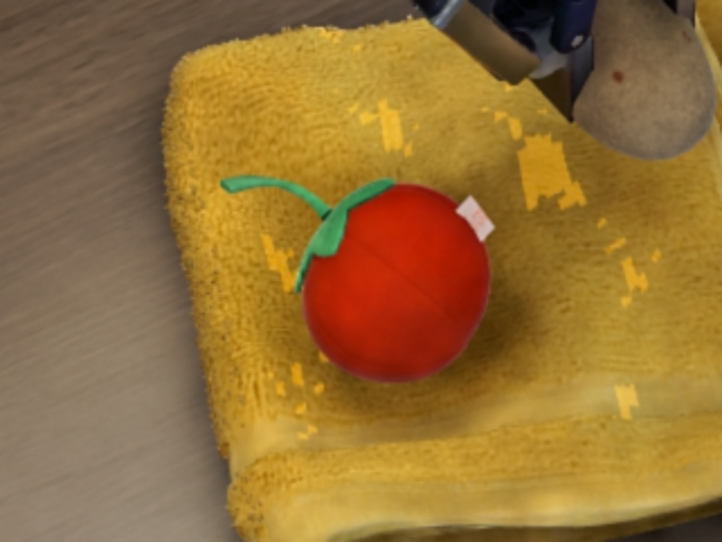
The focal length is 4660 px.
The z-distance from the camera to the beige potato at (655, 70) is 124 cm.
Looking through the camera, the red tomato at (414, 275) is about 122 cm away.
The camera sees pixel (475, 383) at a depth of 126 cm.
